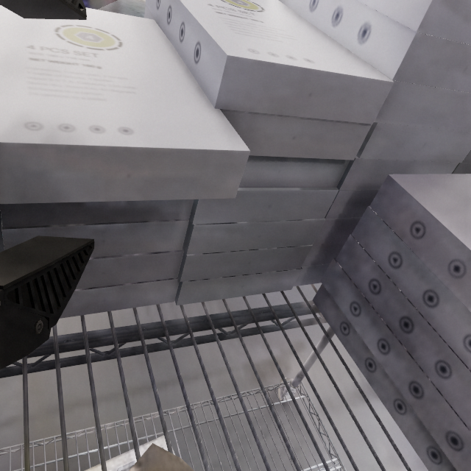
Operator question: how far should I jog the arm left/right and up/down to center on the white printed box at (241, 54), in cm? 7.6 right / 4.1 up
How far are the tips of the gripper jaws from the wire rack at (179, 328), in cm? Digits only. 17.7
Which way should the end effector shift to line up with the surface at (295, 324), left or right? right
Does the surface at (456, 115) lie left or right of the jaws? right
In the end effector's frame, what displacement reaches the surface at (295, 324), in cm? 12.0 right / 17.3 down / 17.1 forward
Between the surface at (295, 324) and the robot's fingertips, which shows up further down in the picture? the surface at (295, 324)
